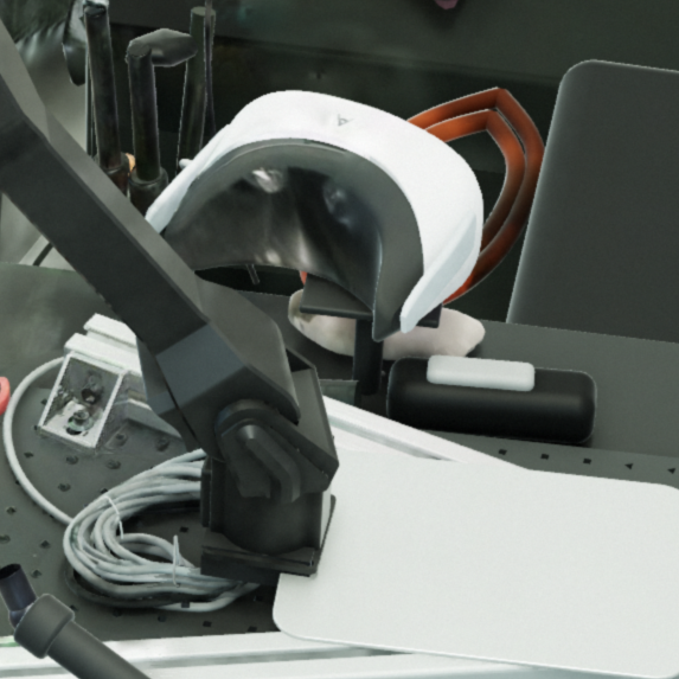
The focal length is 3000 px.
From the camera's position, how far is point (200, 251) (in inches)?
71.56

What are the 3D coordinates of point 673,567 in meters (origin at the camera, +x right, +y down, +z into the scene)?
(0.185, 0.126, 1.663)

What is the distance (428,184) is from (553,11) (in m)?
1.035

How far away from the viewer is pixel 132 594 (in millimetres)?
1663

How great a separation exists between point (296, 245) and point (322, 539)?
24.2cm

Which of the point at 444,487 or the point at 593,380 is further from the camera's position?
the point at 593,380

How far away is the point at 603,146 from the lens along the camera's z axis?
8.178 ft

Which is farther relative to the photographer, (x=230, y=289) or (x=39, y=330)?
(x=39, y=330)

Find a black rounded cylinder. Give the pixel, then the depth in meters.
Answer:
(484,407), 1.811 meters

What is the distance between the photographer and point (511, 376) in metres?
1.812

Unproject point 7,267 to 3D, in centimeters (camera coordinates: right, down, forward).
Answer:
(-21.6, -4.7, 194.8)

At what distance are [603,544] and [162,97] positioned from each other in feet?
3.878

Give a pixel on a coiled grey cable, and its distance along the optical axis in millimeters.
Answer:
(179,587), 1653 millimeters

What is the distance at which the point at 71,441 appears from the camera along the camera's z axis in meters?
1.784

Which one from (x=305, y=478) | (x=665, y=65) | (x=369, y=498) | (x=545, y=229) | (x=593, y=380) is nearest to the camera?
(x=305, y=478)

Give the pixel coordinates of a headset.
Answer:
(352, 180)

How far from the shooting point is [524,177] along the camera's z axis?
254.0 centimetres

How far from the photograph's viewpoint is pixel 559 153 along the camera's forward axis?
248.8 centimetres

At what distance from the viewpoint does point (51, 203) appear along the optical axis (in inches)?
58.39

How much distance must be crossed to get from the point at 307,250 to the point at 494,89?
0.846m
